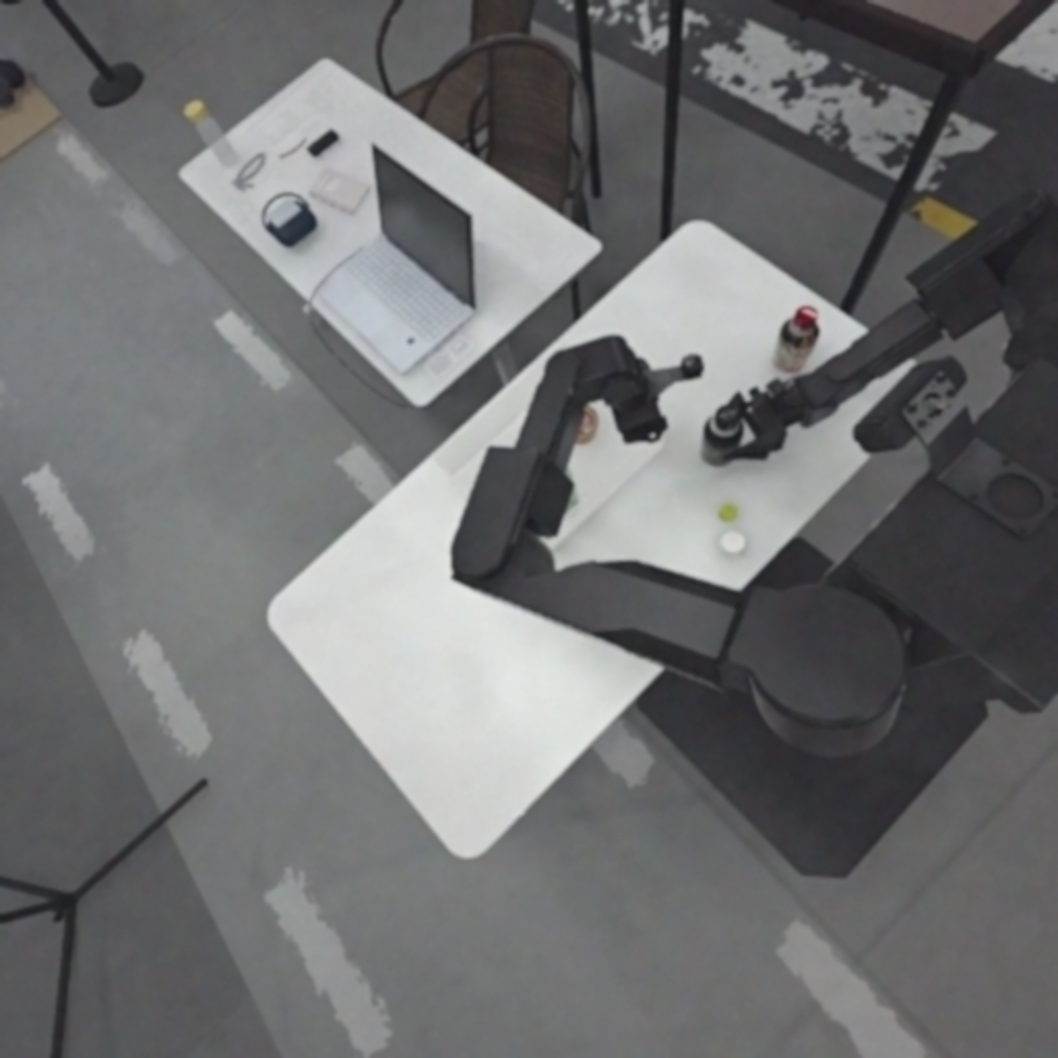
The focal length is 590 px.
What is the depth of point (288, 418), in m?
2.236
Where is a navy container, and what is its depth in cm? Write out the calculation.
Position in the image: (290, 211)
Opposite edges: (271, 235), (305, 201)
Apparent size = √((305 − 271)² + (235 − 201)²) = 48 px
Physical size ≈ 12.8 cm
Distance from the camera = focal length × physical size ÷ apparent size = 590 × 12.8 ÷ 48 = 157.3 cm
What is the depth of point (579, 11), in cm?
173.5
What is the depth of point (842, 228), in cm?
208.6
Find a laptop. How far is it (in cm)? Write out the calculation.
Position in the image: (422, 224)
Opposite edges: (352, 326), (446, 196)
Apparent size = √((446 − 352)² + (326 − 196)²) = 160 px
Physical size ≈ 38.9 cm
Distance from the camera = focal length × physical size ÷ apparent size = 590 × 38.9 ÷ 160 = 143.4 cm
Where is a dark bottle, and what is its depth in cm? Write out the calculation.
Position in the image: (709, 443)
Opposite edges: (700, 437), (739, 446)
Apparent size = √((739 − 700)² + (446 − 437)²) = 40 px
Physical size ≈ 6.4 cm
Distance from the camera = focal length × physical size ÷ apparent size = 590 × 6.4 ÷ 40 = 94.4 cm
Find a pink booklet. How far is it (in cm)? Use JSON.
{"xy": [348, 191], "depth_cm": 163.8}
